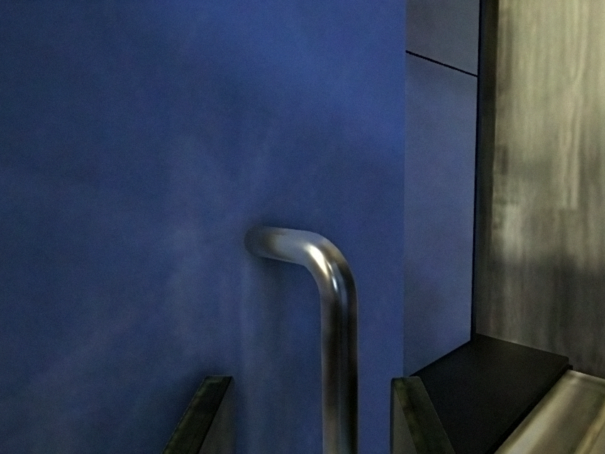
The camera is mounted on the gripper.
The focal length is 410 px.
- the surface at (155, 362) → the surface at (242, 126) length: 6.0 cm
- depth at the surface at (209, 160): 10.0 cm
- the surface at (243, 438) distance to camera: 11.2 cm
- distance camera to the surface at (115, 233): 8.7 cm
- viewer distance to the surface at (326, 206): 12.7 cm
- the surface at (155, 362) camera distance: 9.5 cm
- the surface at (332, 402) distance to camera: 8.8 cm
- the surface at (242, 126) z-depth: 10.5 cm
